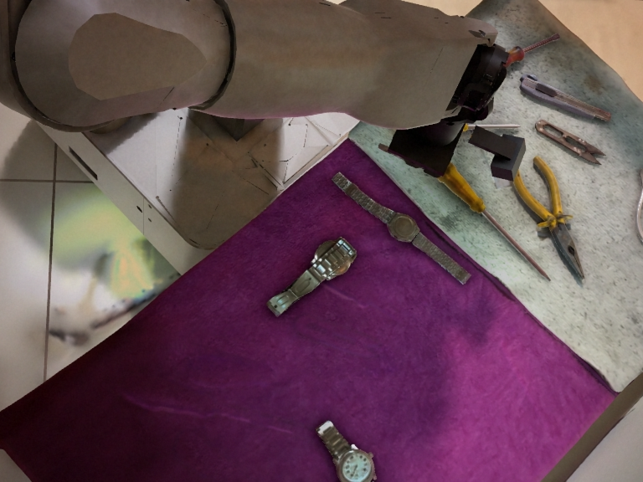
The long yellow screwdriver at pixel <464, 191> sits 1.29 m from the camera.
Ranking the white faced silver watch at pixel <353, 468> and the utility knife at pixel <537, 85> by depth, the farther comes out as the utility knife.
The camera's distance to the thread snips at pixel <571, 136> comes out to 1.35 m.
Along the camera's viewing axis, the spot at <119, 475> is 1.14 m out.
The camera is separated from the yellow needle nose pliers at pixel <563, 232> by 1.30 m.
